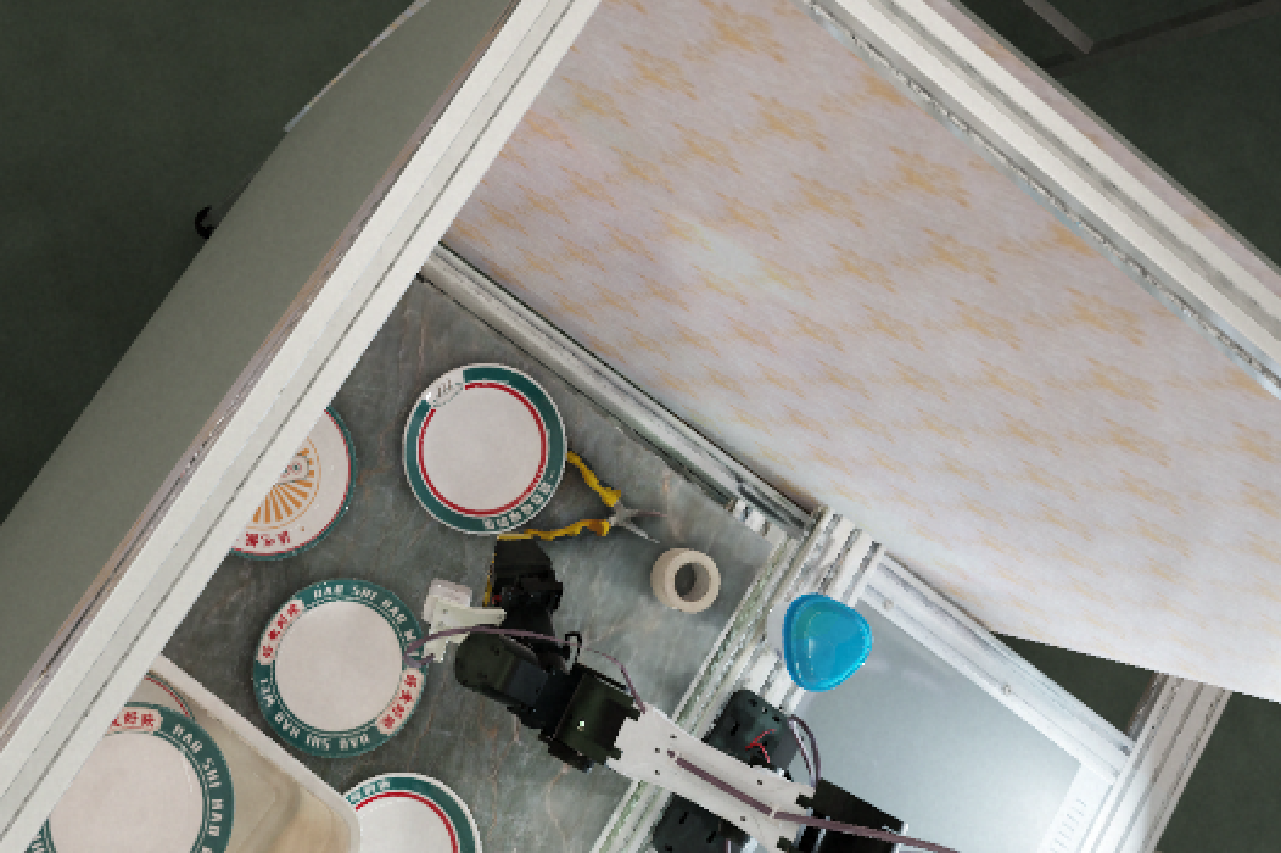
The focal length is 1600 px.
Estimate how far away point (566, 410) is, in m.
1.75
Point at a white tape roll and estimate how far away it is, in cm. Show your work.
Location: (707, 566)
Edges: (650, 580), (720, 580)
Size in pixels = 720 - 650 = 70 px
Actual size ≈ 7.6 cm
Distance = focal length × actual size / size in pixels = 1600 × 7.6 / 70 = 173.7 cm
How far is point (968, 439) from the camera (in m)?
1.34
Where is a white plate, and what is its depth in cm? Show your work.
Location: (485, 439)
Edges: (483, 363), (483, 533)
Size in pixels = 533 - 363 = 170 px
Actual size ≈ 17.9 cm
Distance = focal length × actual size / size in pixels = 1600 × 17.9 / 170 = 168.5 cm
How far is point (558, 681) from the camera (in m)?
1.48
